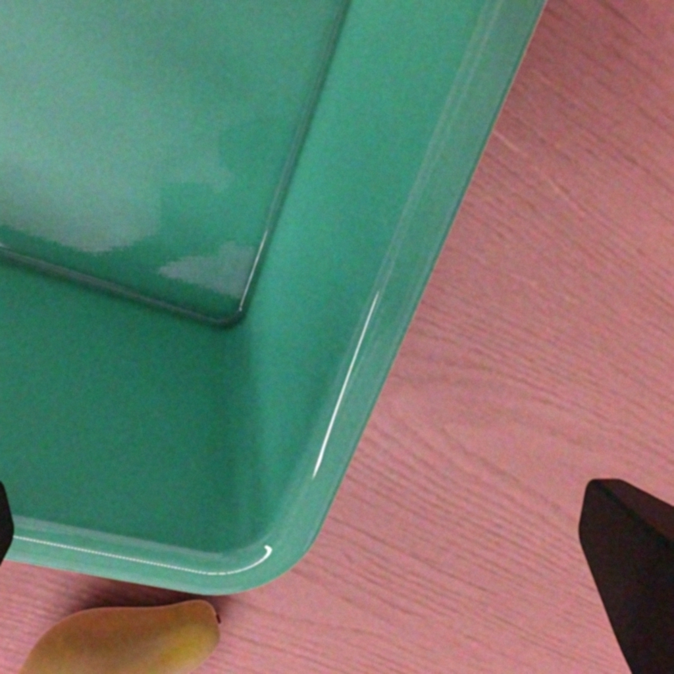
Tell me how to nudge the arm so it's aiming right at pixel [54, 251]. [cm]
11.2 cm left; 0.8 cm up
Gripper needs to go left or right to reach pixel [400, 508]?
right
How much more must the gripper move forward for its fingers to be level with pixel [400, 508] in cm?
approximately 17.6 cm
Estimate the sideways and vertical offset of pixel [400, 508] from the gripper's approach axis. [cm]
4.0 cm right; 13.5 cm down
